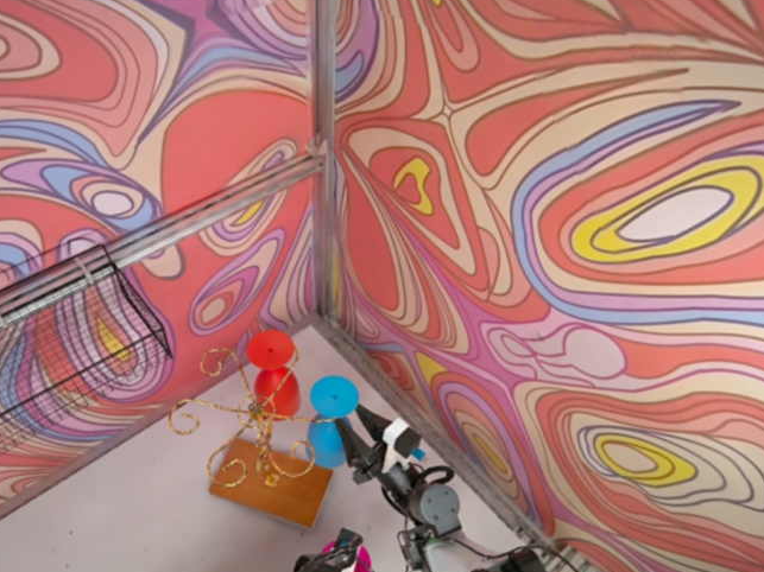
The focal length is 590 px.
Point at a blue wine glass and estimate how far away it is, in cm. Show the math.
Location: (339, 394)
Opposite edges: (310, 393), (357, 404)
Size in pixels = √((357 - 310)² + (404 - 393)²) = 48 px
True size ≈ 7.4 cm
Depth = focal length × true size / size in pixels = 590 × 7.4 / 48 = 91.0 cm
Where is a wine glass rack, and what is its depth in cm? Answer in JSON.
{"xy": [295, 501], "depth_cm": 111.3}
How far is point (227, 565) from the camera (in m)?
1.063
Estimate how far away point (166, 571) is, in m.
1.054
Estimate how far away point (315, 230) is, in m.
1.216
